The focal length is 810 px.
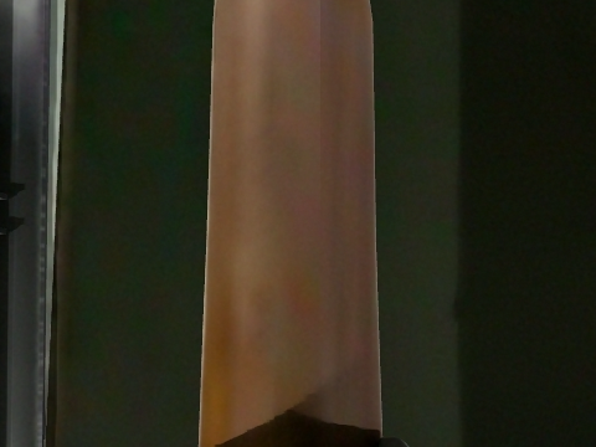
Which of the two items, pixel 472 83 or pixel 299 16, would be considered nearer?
pixel 299 16

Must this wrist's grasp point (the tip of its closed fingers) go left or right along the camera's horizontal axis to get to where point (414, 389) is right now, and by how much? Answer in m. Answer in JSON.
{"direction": "right", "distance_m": 0.026}

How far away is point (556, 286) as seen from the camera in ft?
0.571

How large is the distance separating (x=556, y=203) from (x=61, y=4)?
0.116 meters

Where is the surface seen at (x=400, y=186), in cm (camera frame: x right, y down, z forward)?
(2.2, -0.8, 17.5)

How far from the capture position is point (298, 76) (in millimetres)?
106

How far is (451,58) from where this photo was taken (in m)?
0.178

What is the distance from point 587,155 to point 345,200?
9.1cm

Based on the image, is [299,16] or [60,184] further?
[60,184]

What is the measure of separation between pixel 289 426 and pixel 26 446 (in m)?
0.087

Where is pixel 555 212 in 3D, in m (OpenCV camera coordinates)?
(0.056, -0.002, 0.175)

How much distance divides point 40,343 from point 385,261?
0.074 m

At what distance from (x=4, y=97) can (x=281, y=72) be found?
0.294ft

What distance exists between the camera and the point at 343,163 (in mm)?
108

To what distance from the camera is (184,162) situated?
17.5 centimetres

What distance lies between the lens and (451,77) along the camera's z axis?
0.178m

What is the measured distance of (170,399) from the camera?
17.0 centimetres

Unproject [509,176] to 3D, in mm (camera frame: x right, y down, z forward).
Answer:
(46, -10, 176)

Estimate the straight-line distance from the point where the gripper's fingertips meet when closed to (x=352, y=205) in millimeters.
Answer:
40

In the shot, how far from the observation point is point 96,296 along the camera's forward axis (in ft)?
0.563

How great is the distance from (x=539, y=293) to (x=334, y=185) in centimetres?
8.5

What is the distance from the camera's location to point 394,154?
0.577 ft

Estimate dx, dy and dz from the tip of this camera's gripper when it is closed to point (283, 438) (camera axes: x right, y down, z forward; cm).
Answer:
(0.0, -0.9, -1.1)

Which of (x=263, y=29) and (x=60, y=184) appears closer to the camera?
(x=263, y=29)
